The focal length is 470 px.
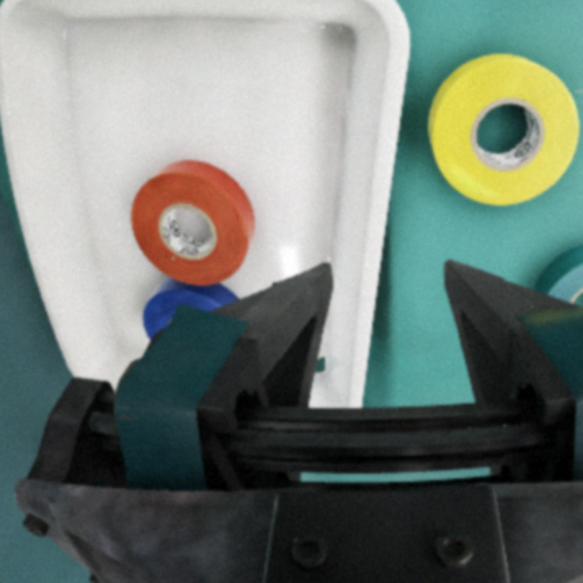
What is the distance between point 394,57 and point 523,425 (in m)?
0.155

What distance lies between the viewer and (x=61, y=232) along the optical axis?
0.948 ft

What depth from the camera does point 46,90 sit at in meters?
0.237

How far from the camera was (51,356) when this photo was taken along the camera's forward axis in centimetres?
37.9

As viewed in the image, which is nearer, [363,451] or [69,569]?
[363,451]

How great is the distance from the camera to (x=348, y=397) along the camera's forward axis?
30.2 centimetres

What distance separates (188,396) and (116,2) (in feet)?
0.666

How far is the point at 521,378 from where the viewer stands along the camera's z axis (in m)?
0.084

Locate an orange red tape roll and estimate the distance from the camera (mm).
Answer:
[146,213], 267 mm

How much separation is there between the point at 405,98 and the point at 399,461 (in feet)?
0.596

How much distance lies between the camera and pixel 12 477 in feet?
1.091

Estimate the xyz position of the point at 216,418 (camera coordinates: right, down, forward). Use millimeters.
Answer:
(-14, 24, 85)

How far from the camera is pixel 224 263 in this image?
27.8cm

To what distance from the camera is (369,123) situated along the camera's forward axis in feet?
0.662

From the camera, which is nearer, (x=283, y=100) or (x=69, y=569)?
(x=283, y=100)

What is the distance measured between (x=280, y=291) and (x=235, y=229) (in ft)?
0.449

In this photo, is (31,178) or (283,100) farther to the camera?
(31,178)

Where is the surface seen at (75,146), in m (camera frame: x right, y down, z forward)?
(-0.143, -0.086, 0.271)

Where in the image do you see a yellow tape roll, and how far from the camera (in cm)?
[546, 95], 17.7 cm
